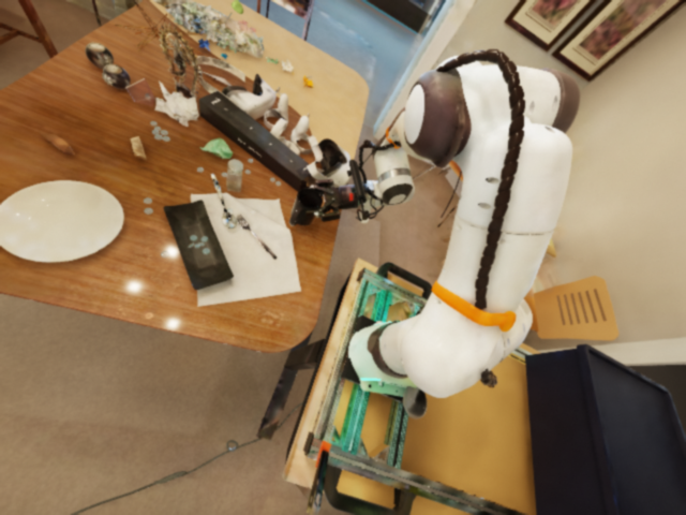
Check whether the distance from the camera to the colorful decoration @ (213, 24) exceeds 52 centimeters. Reply YES or NO.
Answer: YES
I want the one farther from the camera, the black mug @ (301, 205) or point (196, 18). Use a full sentence.
Answer: Of the black mug @ (301, 205) and point (196, 18), the one sitting further away is point (196, 18).
The black tray @ (185, 222) is how far from the camera? Use a full sentence.
Answer: From the lens, the black tray @ (185, 222) is about 71.5 centimeters away.
what's the gap in depth from the white plate @ (31, 217) to point (196, 127)
Use a full sentence.
Answer: From the viewpoint, point (196, 127) is farther than the white plate @ (31, 217) by approximately 28.7 centimeters.
Range to the white placemat @ (270, 278)? Use a full sentence.
Answer: The distance from the camera to the white placemat @ (270, 278) is 76.0 centimeters.
Let me know the depth of the brown ornament @ (179, 57). Use a full sentence.
Answer: The brown ornament @ (179, 57) is at a depth of 77.7 centimeters.
